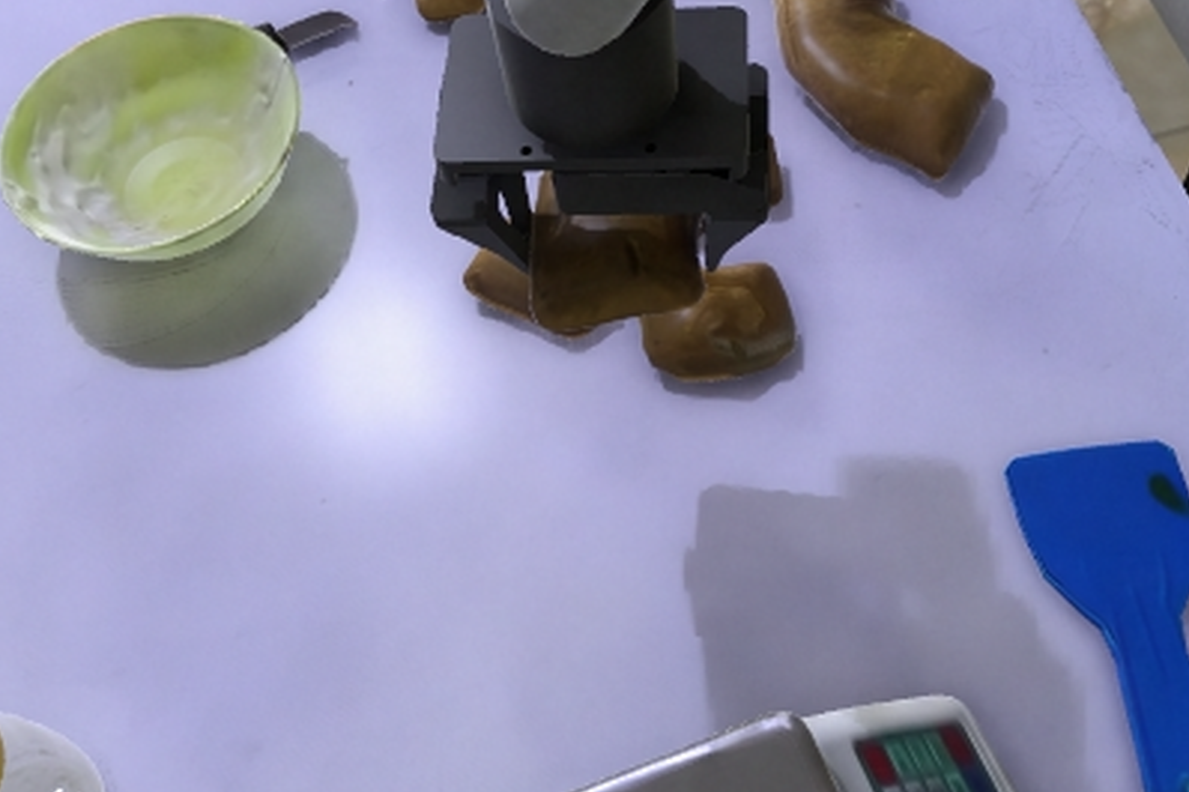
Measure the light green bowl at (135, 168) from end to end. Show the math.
Actual size ≈ 15.4 cm
Edges: (0, 135), (295, 135)
Size in pixels = 295 − 0 = 295 px
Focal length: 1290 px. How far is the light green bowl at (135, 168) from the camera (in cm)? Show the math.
Depth = focal length × actual size ÷ size in pixels = 1290 × 15.4 ÷ 295 = 67.3 cm
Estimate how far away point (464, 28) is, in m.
0.443
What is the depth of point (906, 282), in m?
0.637
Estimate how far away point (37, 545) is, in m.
0.618
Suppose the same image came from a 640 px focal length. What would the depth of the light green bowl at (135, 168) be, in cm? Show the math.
Depth = focal length × actual size ÷ size in pixels = 640 × 15.4 ÷ 295 = 33.4 cm
